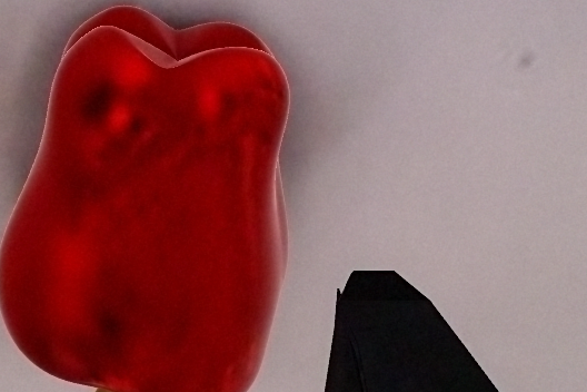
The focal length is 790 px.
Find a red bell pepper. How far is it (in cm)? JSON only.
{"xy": [135, 232], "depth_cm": 11.3}
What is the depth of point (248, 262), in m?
0.118
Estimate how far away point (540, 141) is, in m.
0.152
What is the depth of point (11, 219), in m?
0.126
